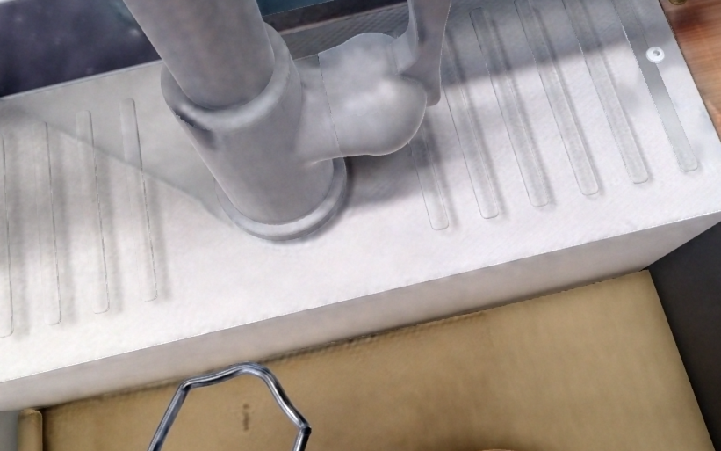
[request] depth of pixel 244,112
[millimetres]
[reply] Around 149 millimetres.
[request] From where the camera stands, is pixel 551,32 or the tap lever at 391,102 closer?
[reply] The tap lever at 391,102, by the look of it.
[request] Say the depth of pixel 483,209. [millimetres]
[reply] Roughly 212 millimetres.
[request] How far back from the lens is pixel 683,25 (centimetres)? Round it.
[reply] About 23 centimetres from the camera.
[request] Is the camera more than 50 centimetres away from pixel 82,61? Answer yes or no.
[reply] No.
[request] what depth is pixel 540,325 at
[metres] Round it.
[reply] Approximately 0.29 metres.
